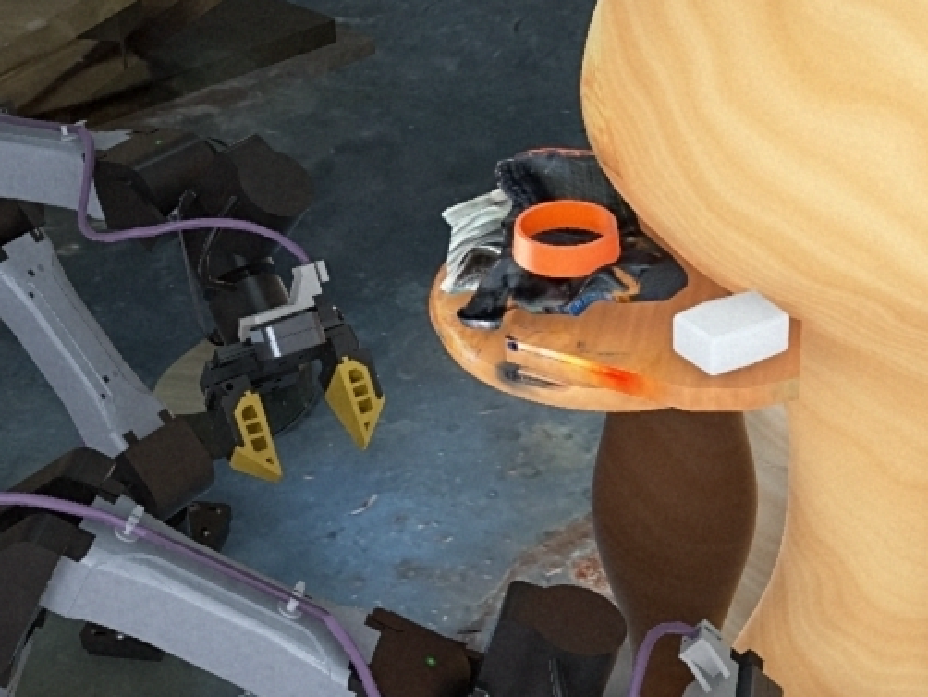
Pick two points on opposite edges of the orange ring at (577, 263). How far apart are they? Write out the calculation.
Physical span ≈ 6.5 cm
Opposite edges: (513, 238), (619, 238)
Span in pixels = 619 - 513 = 106 px
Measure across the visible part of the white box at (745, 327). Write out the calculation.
Physical span ≈ 7.0 cm
Opposite edges: (674, 349), (787, 315)
Span in pixels = sqrt((787 - 674)^2 + (349 - 315)^2) = 118 px
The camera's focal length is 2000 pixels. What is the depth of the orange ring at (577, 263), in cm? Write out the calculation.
Depth = focal length * physical span / span in pixels = 2000 * 6.5 / 106 = 122.6 cm
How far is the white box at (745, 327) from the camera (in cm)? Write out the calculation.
Depth = focal length * physical span / span in pixels = 2000 * 7.0 / 118 = 118.6 cm
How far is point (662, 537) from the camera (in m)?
1.325
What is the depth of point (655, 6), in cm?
119.3
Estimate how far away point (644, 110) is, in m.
1.189
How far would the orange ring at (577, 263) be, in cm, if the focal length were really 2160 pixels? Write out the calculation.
Depth = focal length * physical span / span in pixels = 2160 * 6.5 / 106 = 132.5 cm
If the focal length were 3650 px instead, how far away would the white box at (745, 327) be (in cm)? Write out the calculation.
Depth = focal length * physical span / span in pixels = 3650 * 7.0 / 118 = 216.5 cm
